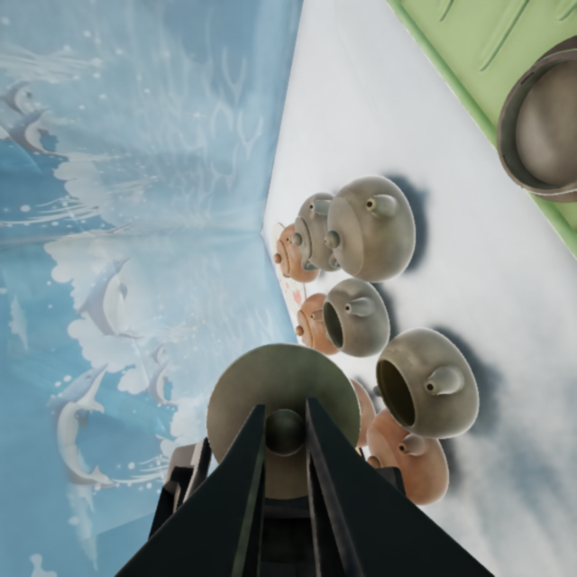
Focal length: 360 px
**Determine whether the dark brown teapot near (394, 230) is positioned farther from the camera than pixel (542, 32). (Y/N)**
Y

**Determine whether pixel (135, 444) is positioned farther from the camera than pixel (464, 430). (Y/N)**
Y

**Determine whether pixel (77, 262) is positioned farther from the camera than pixel (561, 147). (Y/N)**
Y

**Please tell me the depth of pixel (3, 394) as seen from the camera. In centimetres, please. Reply in plain English.**
It's roughly 57.0 cm from the lens.

**Taking depth into account, what's the distance between the dark brown teapot near (394, 230) and pixel (464, 430), in centimetres? Reply in plain English.**
Close to 13.5 cm.

